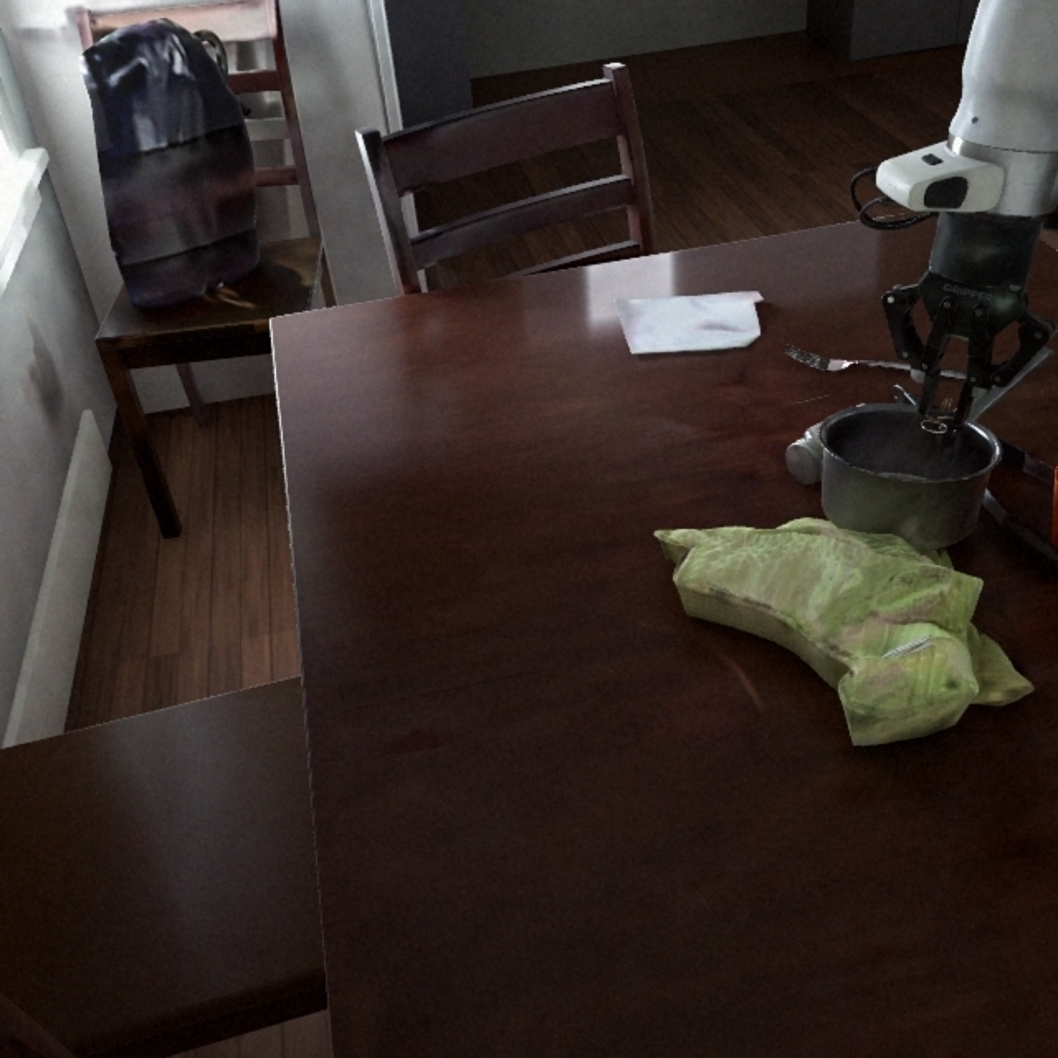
* **the rucksack actual length:** 1.6 feet
* **the rucksack width (real):** 1.0 feet
* **closer: the rucksack or the utensil @ (1022,531):** the utensil
